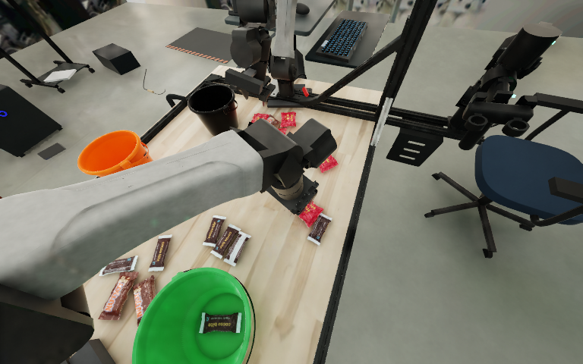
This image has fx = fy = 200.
(1) Can you tell how far the black bucket at (x=207, y=98) is from the camera?
Solution: 26.6 in.
(2) Where along the depth axis is the keyboard at (x=347, y=37), counting from the camera?
Solution: 40.5 in.
(3) Find the distance between the dark candy bar at (x=162, y=251) and the camera.
Solution: 18.4 in.
(4) Tell me how far it is between the green bucket at (x=176, y=305) and the dark candy bar at (x=162, y=251).
Solution: 6.6 in.
(5) Please determine how far apart the keyboard at (x=347, y=37) and the black bucket at (x=207, y=98) are.
Solution: 32.6 in.
(6) Does the green bucket at (x=176, y=305) fall at a range of less than 30 in from the camera?
Solution: Yes.
(7) The spot at (x=339, y=171) or the spot at (x=339, y=42): which one is nearer the camera?
Solution: The spot at (x=339, y=171).
